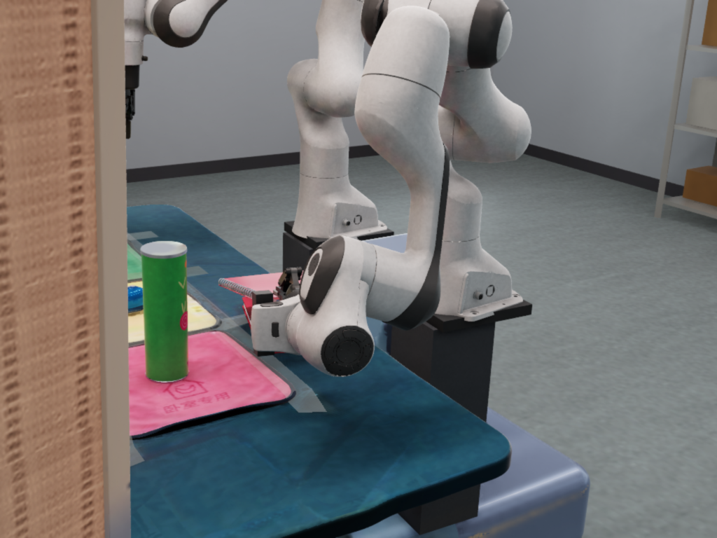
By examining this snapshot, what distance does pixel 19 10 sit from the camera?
65.1cm

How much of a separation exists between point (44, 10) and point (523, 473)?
1612mm

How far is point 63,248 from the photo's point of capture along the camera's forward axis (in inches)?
28.94

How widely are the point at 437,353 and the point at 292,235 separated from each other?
611mm

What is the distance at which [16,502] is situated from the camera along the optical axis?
0.761 meters

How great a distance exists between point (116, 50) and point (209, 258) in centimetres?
126.7

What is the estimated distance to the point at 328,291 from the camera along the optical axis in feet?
3.853

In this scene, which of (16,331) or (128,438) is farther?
(128,438)

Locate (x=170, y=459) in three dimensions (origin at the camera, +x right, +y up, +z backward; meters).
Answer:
(-0.247, -0.251, -1.206)

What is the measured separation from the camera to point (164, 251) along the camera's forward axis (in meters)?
1.347

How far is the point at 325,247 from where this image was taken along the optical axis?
1.193 metres

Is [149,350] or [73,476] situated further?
[149,350]

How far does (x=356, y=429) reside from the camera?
4.261 feet

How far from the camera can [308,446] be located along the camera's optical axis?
49.24 inches

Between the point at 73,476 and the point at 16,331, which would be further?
the point at 73,476

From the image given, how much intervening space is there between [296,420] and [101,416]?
528mm

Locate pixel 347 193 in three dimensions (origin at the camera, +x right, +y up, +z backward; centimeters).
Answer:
(-2.5, 17.1, -208.3)
